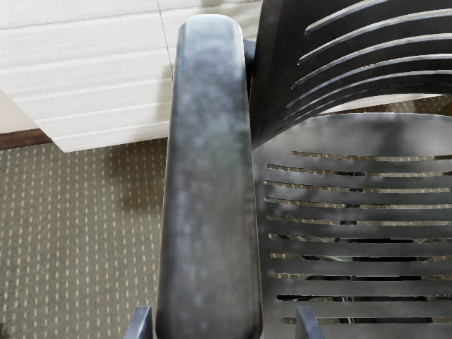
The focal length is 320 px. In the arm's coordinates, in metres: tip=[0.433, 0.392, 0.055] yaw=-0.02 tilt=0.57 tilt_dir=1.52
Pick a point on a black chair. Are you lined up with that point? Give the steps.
Black chair: pixel (232, 145)
Where the gripper would land: (224, 313)
Offset right in the image ≈ 0.004 m
Offset up in the image ≈ 0.094 m
Image right, in the arm's axes = (cos(yaw), sin(yaw)) = (cos(-0.02), sin(-0.02)) = (1.000, -0.020)
Image up, in the arm's axes = (-sin(yaw), cos(yaw)) = (0.020, 1.000)
Move = offset right × image right + offset up × image up = 0.004 × (1.000, -0.020) + 0.094 × (0.020, 1.000) = (0.006, 0.094) m
New position = tip + move = (0.433, 0.392) + (0.006, 0.094) = (0.439, 0.486) m
Distance to move = √(0.006² + 0.094²) = 0.094 m
Lined up (within 0.02 m)? 0.094 ≥ 0.02, so no
